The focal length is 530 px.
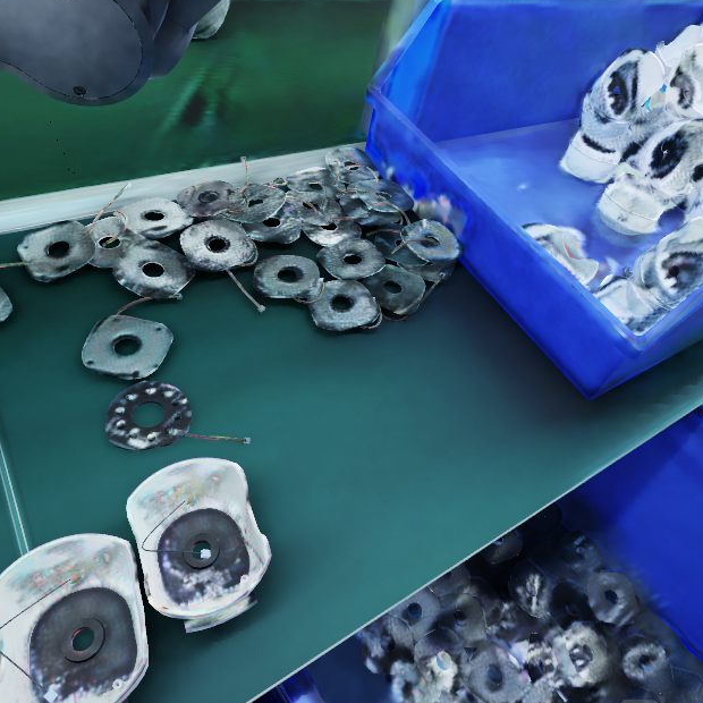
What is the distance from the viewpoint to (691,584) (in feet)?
2.050

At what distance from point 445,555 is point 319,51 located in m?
0.745

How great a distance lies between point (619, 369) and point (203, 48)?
2.232ft

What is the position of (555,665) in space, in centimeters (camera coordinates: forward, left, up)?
(62.0, -23.7, -36.4)

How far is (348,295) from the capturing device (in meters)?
0.472

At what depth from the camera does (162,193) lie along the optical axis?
523 mm

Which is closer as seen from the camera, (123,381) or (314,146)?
(123,381)

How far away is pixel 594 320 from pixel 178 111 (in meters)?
0.517

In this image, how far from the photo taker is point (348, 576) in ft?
1.092

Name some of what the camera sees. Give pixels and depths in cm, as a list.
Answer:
- white housing (186,488): 33.3 cm
- grey ring plate (128,369): 38.8 cm

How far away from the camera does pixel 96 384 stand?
1.259 ft

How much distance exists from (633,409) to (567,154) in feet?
1.231

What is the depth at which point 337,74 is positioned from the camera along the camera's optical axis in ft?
2.501

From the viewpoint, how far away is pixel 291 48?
2.586 ft

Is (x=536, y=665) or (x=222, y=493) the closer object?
(x=222, y=493)

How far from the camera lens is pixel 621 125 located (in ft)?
2.244

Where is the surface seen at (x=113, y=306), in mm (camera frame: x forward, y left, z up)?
(430, 192, 36)
